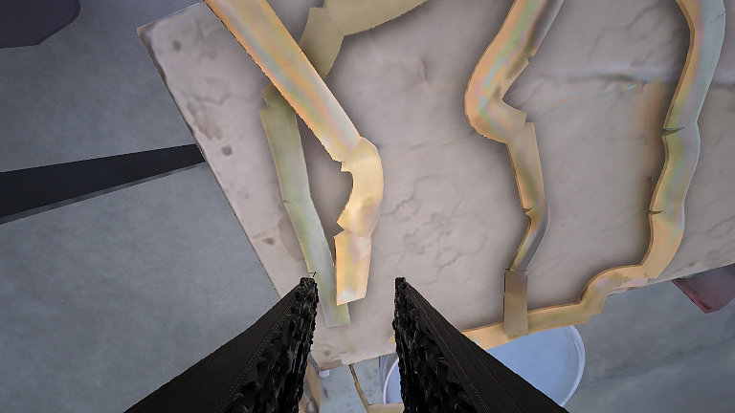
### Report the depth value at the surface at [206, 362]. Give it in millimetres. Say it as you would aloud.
Forty-four millimetres.

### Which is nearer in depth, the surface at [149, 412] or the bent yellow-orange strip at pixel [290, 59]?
The surface at [149, 412].

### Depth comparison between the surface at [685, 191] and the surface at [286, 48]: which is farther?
The surface at [685, 191].

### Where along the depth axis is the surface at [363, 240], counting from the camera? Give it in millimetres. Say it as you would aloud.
One hundred sixty-two millimetres.

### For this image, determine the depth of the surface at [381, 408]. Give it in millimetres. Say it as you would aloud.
Three hundred sixty-four millimetres.

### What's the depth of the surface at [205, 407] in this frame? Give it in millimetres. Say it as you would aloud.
Thirty-five millimetres.

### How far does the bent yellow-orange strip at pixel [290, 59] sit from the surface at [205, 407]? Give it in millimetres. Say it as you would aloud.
One hundred twenty-five millimetres.

